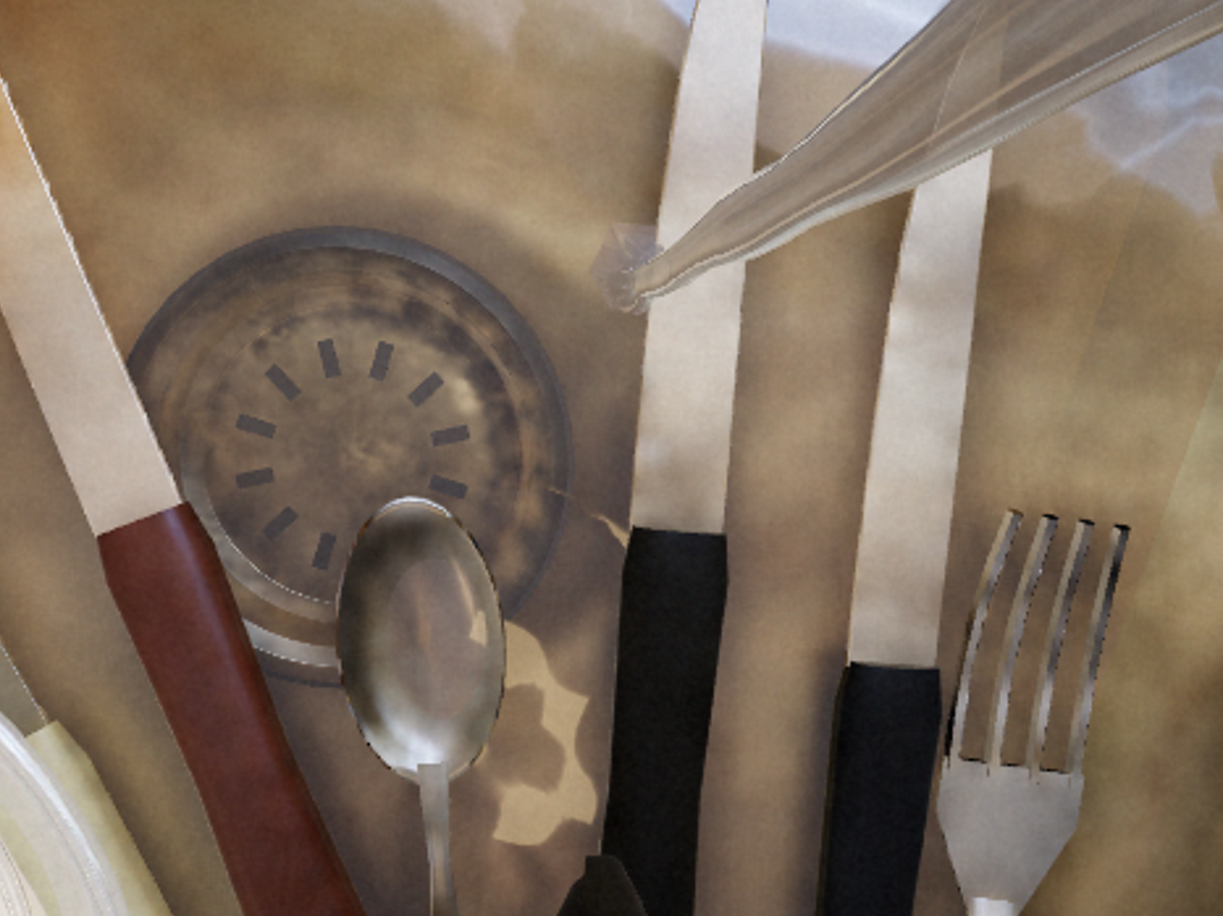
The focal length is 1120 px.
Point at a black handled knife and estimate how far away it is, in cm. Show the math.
Location: (681, 381)
Edge pixels: (619, 611), (723, 621)
Span in the image = √((723 - 619)² + (621 - 611)²) = 104 px
Real span ≈ 1.5 cm
Distance from the camera = focal length · real span / span in the image = 1120 · 1.5 / 104 = 16.2 cm
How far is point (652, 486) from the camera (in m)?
0.17
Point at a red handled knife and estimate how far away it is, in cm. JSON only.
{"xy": [153, 552], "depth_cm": 16.2}
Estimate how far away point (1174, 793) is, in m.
0.17
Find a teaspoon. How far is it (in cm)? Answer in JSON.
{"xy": [360, 657], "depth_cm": 16.9}
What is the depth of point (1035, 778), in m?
0.17
